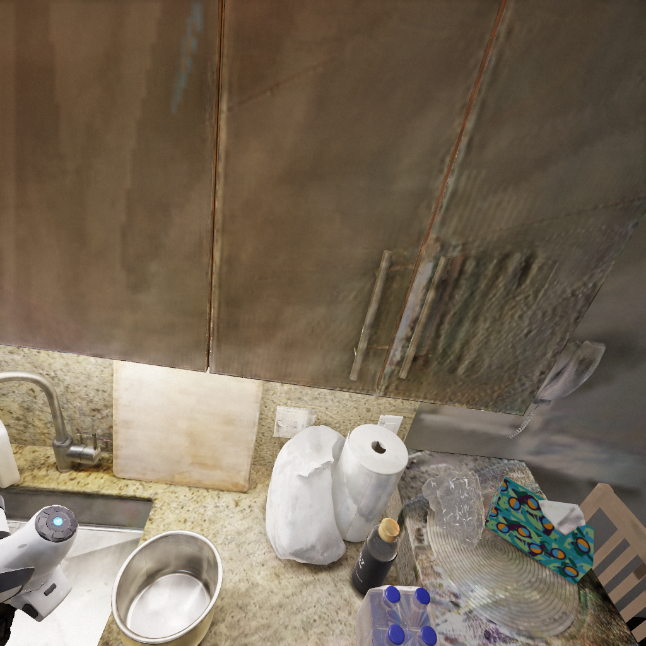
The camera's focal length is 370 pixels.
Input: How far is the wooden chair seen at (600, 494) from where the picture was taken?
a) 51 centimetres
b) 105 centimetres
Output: b) 105 centimetres
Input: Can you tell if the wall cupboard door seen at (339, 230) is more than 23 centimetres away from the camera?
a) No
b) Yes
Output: b) Yes
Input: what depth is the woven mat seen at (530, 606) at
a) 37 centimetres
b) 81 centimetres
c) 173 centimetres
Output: b) 81 centimetres
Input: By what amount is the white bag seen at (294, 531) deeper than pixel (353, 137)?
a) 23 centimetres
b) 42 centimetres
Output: b) 42 centimetres
